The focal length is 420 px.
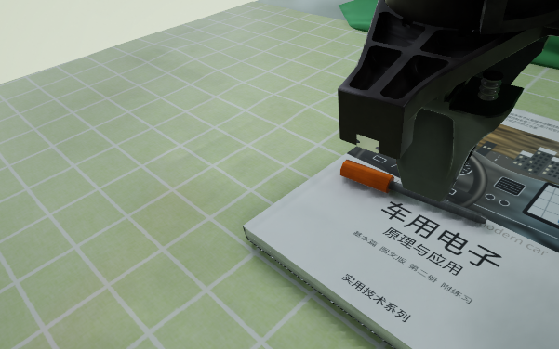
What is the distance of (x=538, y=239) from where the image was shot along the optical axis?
9.31 inches

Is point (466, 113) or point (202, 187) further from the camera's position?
point (202, 187)

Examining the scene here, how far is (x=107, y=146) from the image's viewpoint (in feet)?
1.25

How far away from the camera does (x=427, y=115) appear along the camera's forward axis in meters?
0.17

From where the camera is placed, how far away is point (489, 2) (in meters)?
0.12

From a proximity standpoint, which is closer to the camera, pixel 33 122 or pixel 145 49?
pixel 33 122

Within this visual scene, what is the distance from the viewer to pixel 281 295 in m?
0.24

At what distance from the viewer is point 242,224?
0.950 feet

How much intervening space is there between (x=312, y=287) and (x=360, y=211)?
2.26 inches

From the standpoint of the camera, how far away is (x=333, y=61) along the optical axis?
48.9 cm

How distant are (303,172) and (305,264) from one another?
109 mm

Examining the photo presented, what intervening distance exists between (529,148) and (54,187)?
1.189 ft

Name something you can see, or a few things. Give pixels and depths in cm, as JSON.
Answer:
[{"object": "pin", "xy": [367, 173], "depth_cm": 27.6}]

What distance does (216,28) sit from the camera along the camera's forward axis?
608 mm

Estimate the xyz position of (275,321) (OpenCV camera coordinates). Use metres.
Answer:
(-0.002, 0.080, 0.229)

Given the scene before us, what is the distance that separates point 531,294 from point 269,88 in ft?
1.03

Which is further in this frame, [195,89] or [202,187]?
[195,89]

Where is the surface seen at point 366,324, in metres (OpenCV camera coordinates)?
(0.045, 0.078, 0.220)
